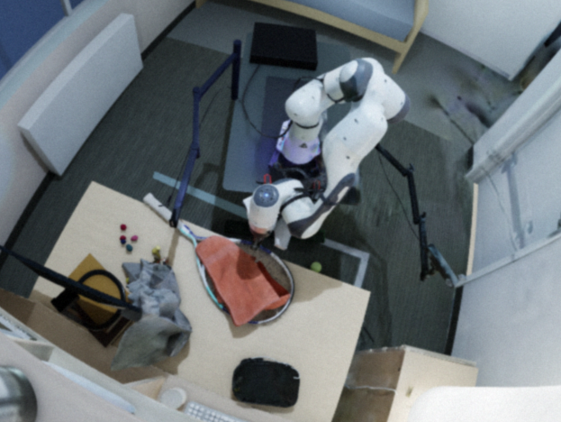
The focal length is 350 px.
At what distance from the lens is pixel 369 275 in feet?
6.944

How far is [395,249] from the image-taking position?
2.218 metres

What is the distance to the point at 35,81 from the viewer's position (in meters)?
1.539

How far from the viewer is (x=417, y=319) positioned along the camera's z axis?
203.6cm

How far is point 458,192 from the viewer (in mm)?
2505

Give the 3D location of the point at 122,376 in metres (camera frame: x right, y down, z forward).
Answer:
(-0.538, 0.569, 1.018)

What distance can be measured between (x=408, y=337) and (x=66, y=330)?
186.5cm

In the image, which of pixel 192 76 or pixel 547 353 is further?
pixel 192 76

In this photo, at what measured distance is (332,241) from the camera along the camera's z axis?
217.6 cm

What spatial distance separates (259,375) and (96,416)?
75.1cm

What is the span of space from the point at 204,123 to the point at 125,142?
586 mm

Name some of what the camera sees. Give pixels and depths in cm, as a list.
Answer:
- orange towel [246,293]: 114.7 cm
- black box [301,41]: 172.4 cm
- tennis racket [260,322]: 117.0 cm
- black pouch [259,379]: 105.1 cm
- gray cloth [136,347]: 79.0 cm

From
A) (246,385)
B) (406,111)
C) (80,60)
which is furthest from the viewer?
(80,60)

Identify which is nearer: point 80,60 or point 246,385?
point 246,385

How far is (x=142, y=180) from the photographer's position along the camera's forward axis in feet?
7.061

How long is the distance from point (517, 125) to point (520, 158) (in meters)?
0.230

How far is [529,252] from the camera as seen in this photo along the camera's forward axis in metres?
1.509

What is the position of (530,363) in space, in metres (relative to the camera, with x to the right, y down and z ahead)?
(1.139, 0.695, 1.191)
